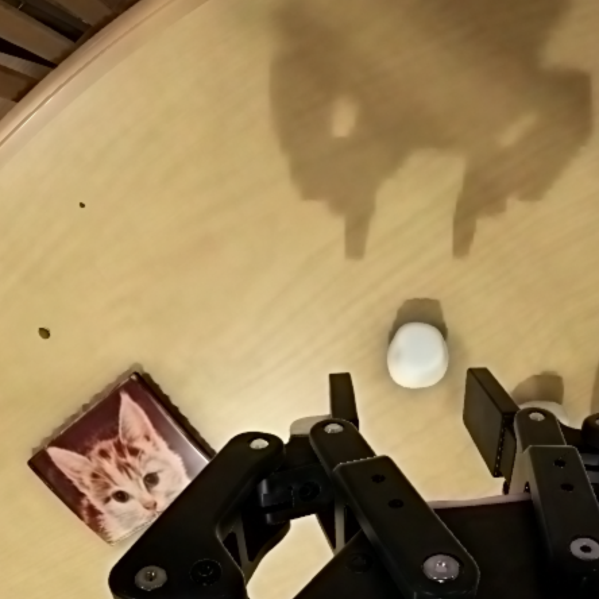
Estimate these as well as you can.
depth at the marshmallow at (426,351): 21.2 cm
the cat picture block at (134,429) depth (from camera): 24.3 cm
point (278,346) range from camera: 23.8 cm
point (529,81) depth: 20.3 cm
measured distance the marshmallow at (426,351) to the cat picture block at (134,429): 15.1 cm
